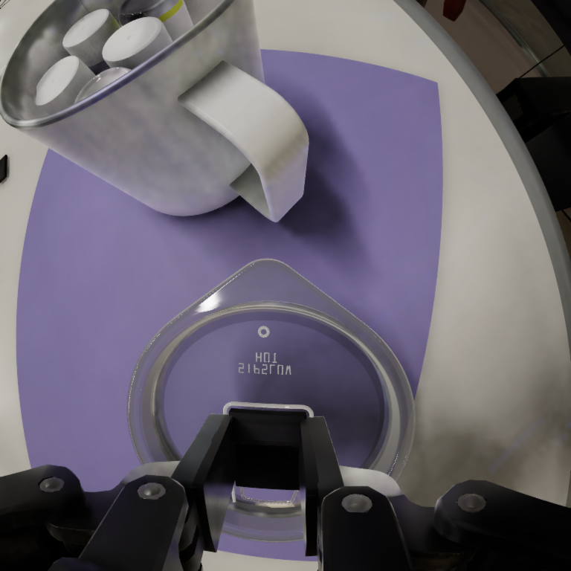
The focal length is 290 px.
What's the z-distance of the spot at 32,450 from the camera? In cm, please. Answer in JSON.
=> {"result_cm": 14.4}
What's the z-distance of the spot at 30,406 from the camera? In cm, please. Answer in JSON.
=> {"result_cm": 14.4}
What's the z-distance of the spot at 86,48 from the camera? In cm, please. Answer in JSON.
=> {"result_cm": 6.2}
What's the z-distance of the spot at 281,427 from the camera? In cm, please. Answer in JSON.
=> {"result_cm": 7.7}
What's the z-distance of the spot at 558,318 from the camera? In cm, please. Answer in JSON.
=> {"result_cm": 13.9}
